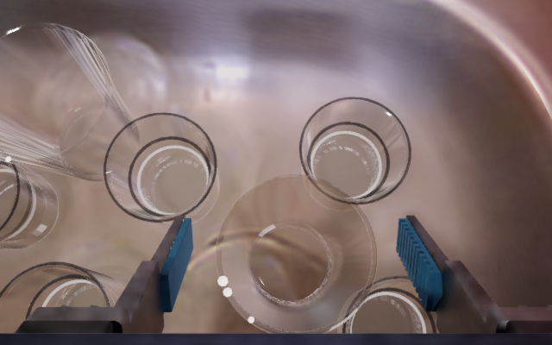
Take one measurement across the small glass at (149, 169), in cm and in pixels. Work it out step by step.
True span ≈ 5.7 cm
Endpoints: (103, 173), (217, 165)
Span in pixels = √((217 - 103)² + (173 - 165)²) = 114 px
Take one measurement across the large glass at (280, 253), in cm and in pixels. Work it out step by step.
True span ≈ 7.0 cm
Endpoints: (215, 253), (377, 253)
Span in pixels = 377 - 215 = 162 px
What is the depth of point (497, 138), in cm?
26.9
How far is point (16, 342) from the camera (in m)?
0.114
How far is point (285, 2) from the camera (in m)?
0.284
